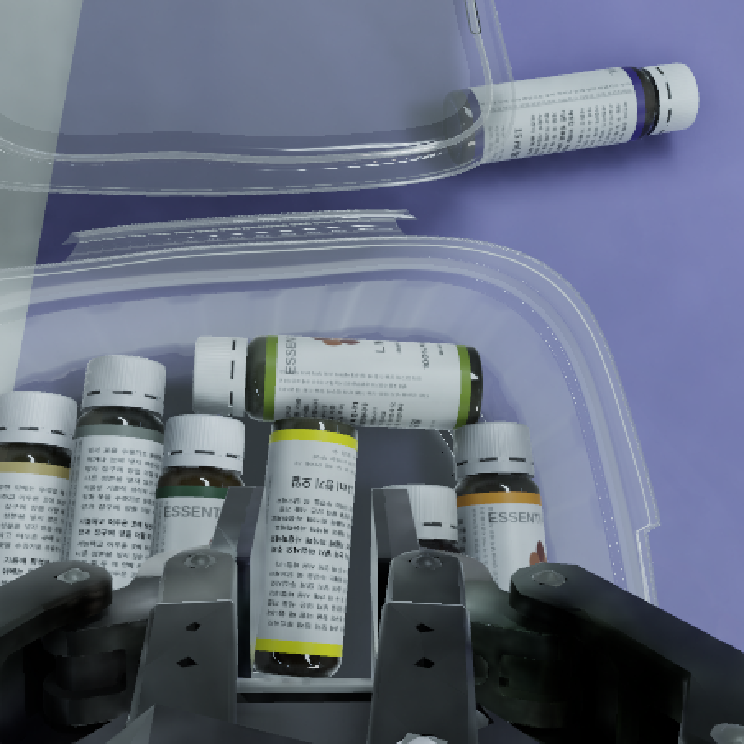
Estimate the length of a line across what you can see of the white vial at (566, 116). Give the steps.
Actual size ≈ 2.3 cm
Edges: (560, 75), (571, 149)
Size in pixels = √((571 - 560)² + (149 - 75)²) = 75 px
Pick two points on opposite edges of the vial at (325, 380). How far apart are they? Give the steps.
Actual size ≈ 7.7 cm
Edges: (193, 374), (482, 388)
Size in pixels = √((482 - 193)² + (388 - 374)²) = 289 px
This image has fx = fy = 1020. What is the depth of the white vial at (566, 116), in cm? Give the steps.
Distance from the camera = focal length · actual size / size in pixels = 1020 · 2.3 / 75 = 31.3 cm
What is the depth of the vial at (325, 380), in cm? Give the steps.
Distance from the camera = focal length · actual size / size in pixels = 1020 · 7.7 / 289 = 27.2 cm
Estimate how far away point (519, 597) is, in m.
0.153
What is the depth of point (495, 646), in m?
0.154
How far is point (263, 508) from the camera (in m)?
0.202
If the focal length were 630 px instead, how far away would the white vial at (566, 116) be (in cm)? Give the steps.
Distance from the camera = focal length · actual size / size in pixels = 630 · 2.3 / 75 = 19.3 cm
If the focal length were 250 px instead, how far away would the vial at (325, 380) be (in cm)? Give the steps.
Distance from the camera = focal length · actual size / size in pixels = 250 · 7.7 / 289 = 6.7 cm
